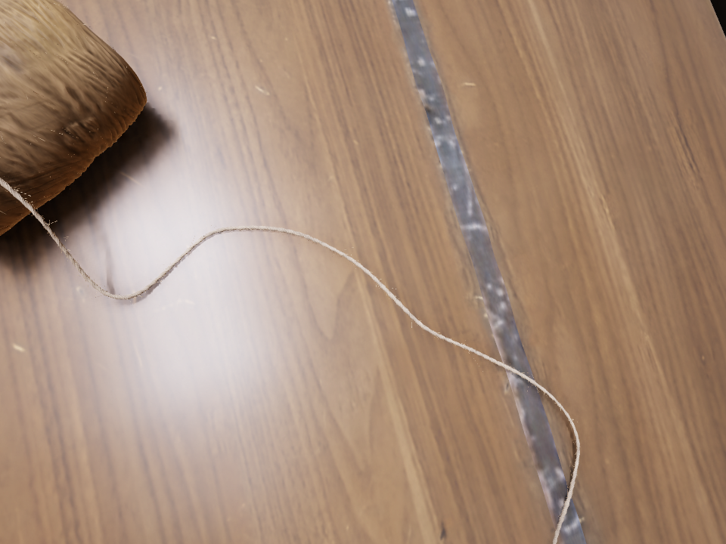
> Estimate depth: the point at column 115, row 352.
22.3 centimetres.
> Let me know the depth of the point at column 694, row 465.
24.7 centimetres.
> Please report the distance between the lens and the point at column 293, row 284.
24.0 centimetres.
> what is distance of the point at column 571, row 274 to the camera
26.2 centimetres.
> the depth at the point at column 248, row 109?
25.7 centimetres.
